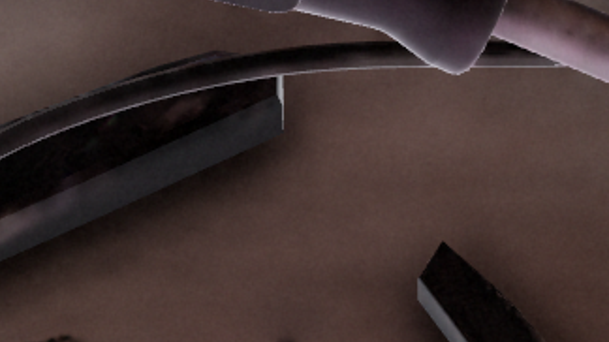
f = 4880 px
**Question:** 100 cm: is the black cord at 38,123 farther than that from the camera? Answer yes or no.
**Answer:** No.

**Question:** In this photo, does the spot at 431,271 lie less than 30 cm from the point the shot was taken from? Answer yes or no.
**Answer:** No.

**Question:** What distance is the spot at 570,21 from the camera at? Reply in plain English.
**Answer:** The estimated depth of the spot at 570,21 from the camera is 51.3 cm.

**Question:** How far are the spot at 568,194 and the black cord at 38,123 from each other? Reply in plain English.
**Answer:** Going straight from the spot at 568,194 to the black cord at 38,123 covers 6.9 cm.

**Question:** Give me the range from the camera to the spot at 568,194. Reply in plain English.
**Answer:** The depth of the spot at 568,194 is 61.1 cm.

